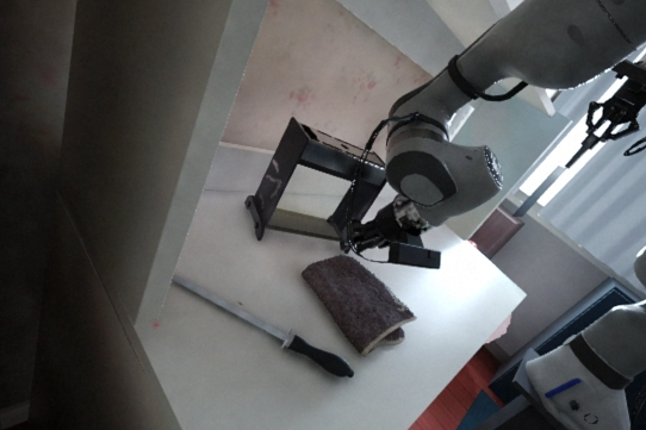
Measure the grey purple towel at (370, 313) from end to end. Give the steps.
Actual size ≈ 19.6 cm
Edge pixels: (329, 258), (394, 345)
Size in the image = √((394 − 329)² + (345 − 258)²) = 109 px
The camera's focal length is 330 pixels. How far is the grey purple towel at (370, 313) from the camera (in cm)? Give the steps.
Distance from the camera = focal length × actual size ÷ size in the image = 330 × 19.6 ÷ 109 = 59.3 cm
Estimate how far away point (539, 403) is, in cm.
66.6
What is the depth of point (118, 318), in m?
0.40
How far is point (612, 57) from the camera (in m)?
0.31
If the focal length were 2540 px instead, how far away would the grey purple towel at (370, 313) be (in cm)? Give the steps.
Distance from the camera = focal length × actual size ÷ size in the image = 2540 × 19.6 ÷ 109 = 456.7 cm
